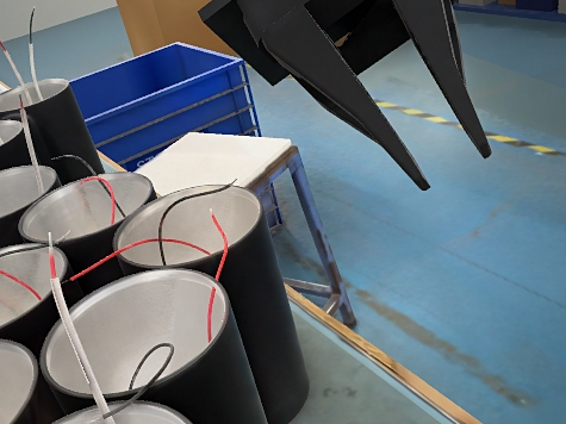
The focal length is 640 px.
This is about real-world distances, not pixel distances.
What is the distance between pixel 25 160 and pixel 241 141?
87.0 centimetres

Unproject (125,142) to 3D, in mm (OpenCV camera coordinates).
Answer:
(-448, -198, 1850)

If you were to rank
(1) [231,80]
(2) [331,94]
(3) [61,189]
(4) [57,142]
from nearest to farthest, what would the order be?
1. (2) [331,94]
2. (3) [61,189]
3. (4) [57,142]
4. (1) [231,80]

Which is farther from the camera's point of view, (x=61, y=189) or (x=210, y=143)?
(x=210, y=143)

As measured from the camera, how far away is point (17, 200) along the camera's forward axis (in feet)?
1.81

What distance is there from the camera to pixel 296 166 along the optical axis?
4.718ft

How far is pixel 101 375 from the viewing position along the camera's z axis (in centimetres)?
36.3

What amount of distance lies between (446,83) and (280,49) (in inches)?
2.41

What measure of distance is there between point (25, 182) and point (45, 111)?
174 millimetres

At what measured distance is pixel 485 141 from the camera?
0.741 ft

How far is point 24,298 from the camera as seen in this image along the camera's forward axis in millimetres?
440

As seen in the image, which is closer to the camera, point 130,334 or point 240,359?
point 240,359

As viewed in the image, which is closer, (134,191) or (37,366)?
(37,366)

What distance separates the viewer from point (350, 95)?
23.3cm

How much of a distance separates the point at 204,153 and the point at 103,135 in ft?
1.59

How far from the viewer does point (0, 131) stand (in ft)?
2.19

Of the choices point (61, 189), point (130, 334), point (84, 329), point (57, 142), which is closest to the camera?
point (84, 329)

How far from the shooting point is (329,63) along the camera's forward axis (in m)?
0.23

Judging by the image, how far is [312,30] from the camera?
0.23 meters

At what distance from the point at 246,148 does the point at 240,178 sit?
14.3 cm

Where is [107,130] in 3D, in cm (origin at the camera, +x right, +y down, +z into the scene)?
(-48.8, -22.7, 180.9)

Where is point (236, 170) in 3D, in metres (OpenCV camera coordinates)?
(-0.097, -0.085, 1.340)

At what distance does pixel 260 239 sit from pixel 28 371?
5.73 inches
